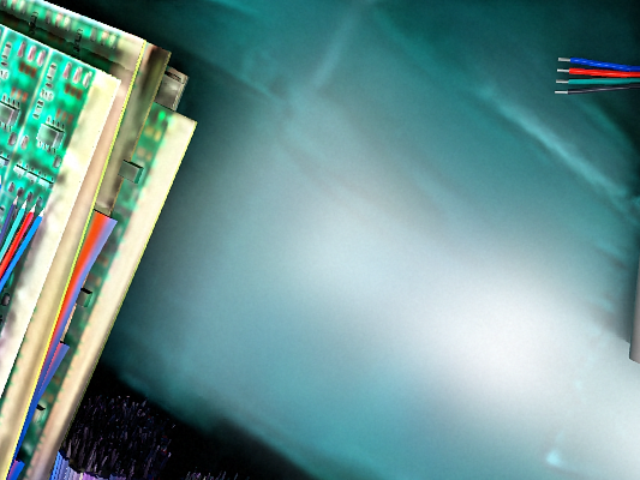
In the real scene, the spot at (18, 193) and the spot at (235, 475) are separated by 0.093 meters, point to point.
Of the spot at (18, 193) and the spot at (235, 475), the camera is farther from the spot at (235, 475).
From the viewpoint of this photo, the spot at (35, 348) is 0.166 meters away.
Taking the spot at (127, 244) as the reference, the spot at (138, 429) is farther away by 0.031 meters.
